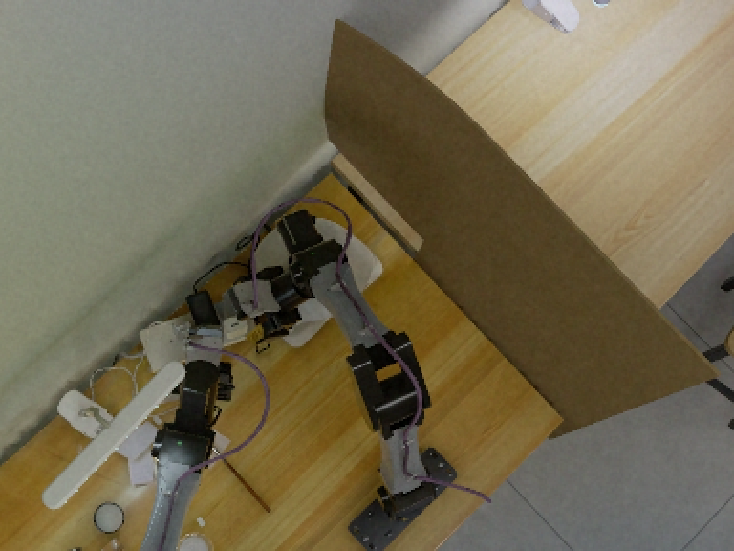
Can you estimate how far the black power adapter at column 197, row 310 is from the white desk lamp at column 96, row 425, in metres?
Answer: 0.25
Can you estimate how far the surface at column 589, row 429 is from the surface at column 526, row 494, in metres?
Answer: 0.22
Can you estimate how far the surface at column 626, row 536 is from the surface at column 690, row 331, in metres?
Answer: 0.53
